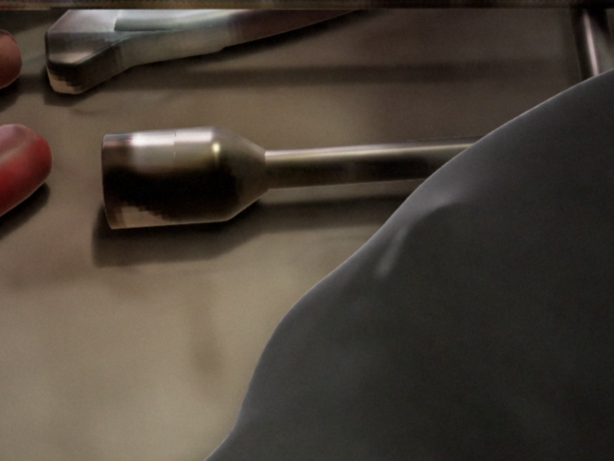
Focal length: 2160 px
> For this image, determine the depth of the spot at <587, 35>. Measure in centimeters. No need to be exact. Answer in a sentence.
Relative to the camera, the spot at <587, 35> sits at a depth of 48 cm.
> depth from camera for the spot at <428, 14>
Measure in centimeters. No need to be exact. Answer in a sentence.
Looking through the camera, the spot at <428, 14> is about 51 cm away.
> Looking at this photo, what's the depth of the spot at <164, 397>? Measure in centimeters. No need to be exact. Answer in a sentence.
From where the picture was taken, the spot at <164, 397> is about 43 cm away.
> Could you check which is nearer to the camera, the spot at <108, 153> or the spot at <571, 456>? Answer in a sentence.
Between the spot at <108, 153> and the spot at <571, 456>, the one more in the foreground is the spot at <571, 456>.
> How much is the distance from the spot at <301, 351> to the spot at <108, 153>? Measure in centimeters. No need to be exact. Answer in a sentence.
In the real scene, the spot at <301, 351> and the spot at <108, 153> are separated by 7 cm, point to point.
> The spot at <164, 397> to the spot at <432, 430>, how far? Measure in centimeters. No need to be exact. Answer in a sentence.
The vector from the spot at <164, 397> to the spot at <432, 430> has a length of 6 cm.
